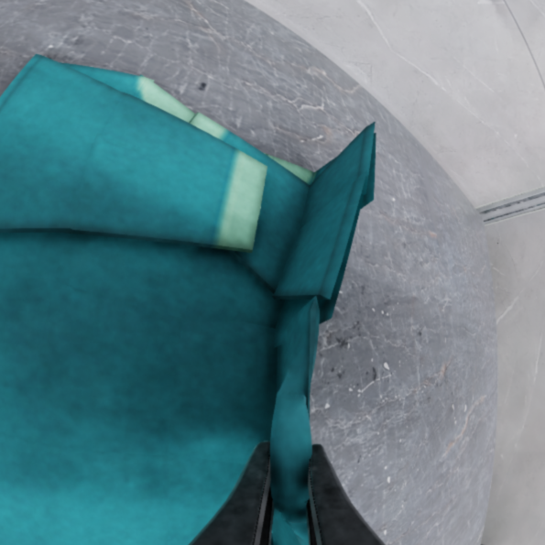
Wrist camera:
The point at (x=151, y=49) lies at roughly 18 cm from the camera.
The point at (x=291, y=41) lies at roughly 28 cm from the camera.
The point at (x=293, y=313) lies at roughly 16 cm from the camera.
The point at (x=267, y=291) lies at roughly 19 cm from the camera.
The point at (x=370, y=178) lies at roughly 15 cm from the camera.
